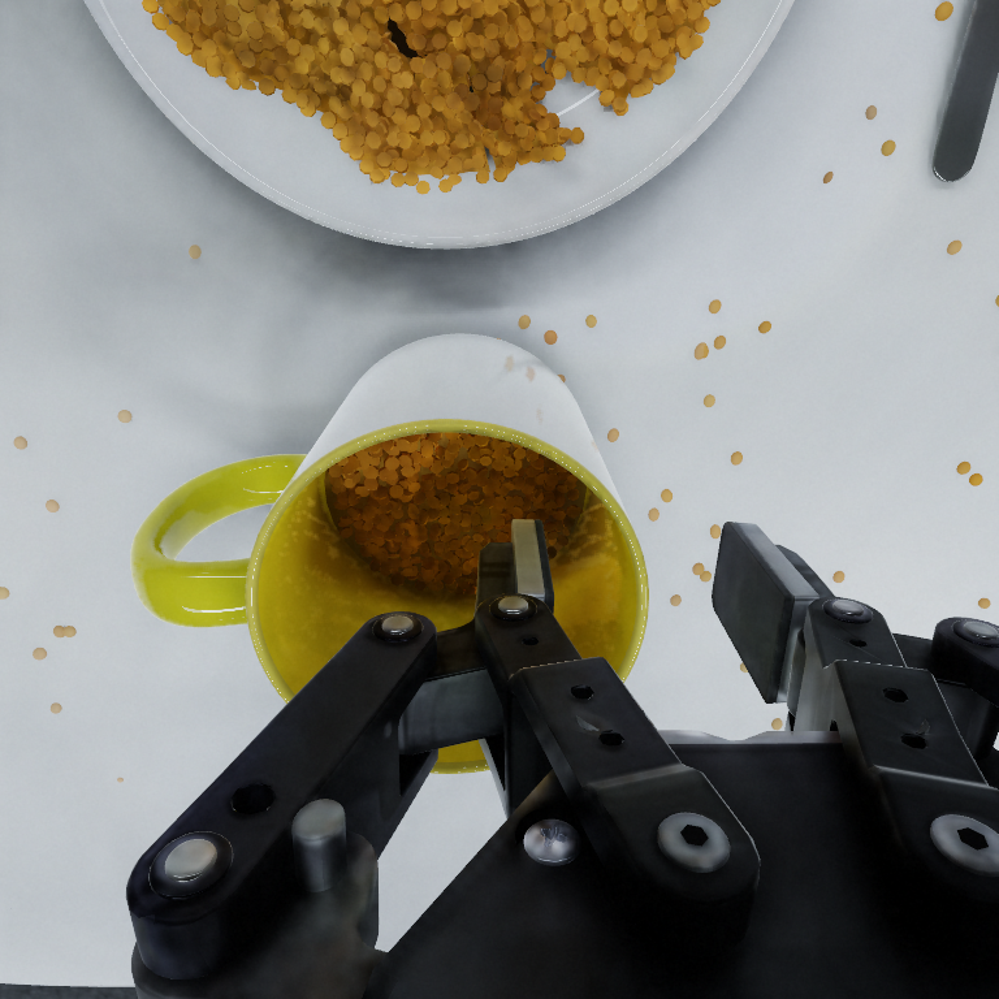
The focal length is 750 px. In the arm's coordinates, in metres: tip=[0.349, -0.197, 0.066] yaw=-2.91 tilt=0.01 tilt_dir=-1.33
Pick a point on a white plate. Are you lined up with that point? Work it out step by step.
White plate: pixel (625, 155)
Spot straight below the gripper: (583, 452)
Offset right in the image ≈ 0.004 m
Offset up in the image ≈ 0.085 m
Image right, in the arm's axes = (cos(yaw), sin(yaw)) = (cos(-2.91), sin(-2.91)) = (-0.973, -0.230)
Image up, in the arm's axes = (-sin(yaw), cos(yaw)) = (0.230, -0.973)
Move = offset right · image right + offset up · image up = 0.004 · (-0.973, -0.230) + 0.085 · (0.230, -0.973) = (0.016, -0.084) m
New position = tip + move = (0.349, -0.197) + (0.016, -0.084) = (0.365, -0.281) m
Distance to move = √(0.016² + (-0.084)²) = 0.086 m
Lined up (within 0.02 m)? 0.086 ≥ 0.02, so no
